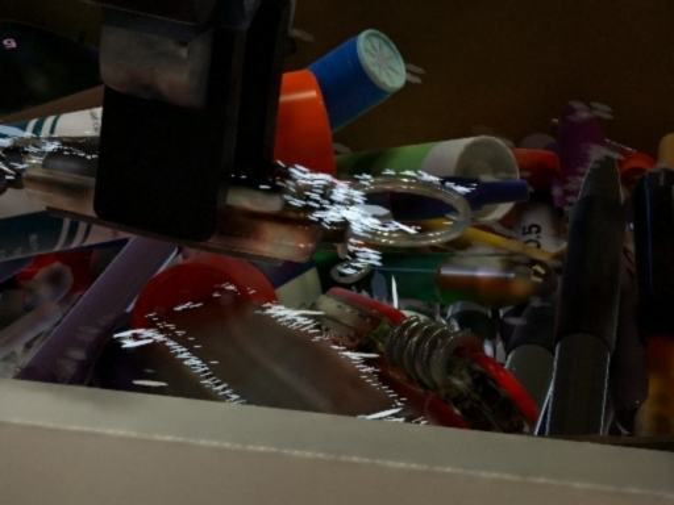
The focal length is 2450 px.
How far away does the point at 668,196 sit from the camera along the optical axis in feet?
1.594

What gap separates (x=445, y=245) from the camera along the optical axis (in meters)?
0.532

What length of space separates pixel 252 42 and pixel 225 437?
9.7 cm

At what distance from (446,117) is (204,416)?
248 millimetres

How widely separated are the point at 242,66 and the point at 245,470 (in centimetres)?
9.9

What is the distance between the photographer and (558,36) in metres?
0.579

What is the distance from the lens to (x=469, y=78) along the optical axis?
58.5 cm

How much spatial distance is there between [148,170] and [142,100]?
1.2 cm

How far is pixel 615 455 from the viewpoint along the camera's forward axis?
1.143 feet

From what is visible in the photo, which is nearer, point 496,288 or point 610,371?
point 610,371

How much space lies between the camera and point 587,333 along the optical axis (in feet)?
1.499

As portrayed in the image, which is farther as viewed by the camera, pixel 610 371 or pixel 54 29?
pixel 54 29

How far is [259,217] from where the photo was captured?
16.21 inches

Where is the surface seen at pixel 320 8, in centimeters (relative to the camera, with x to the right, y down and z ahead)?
(-0.4, -5.8, 58.3)

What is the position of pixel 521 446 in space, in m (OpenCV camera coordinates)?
(0.026, 0.028, 0.349)

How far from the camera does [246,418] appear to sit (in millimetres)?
352

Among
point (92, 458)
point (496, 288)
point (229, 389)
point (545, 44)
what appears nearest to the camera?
point (92, 458)
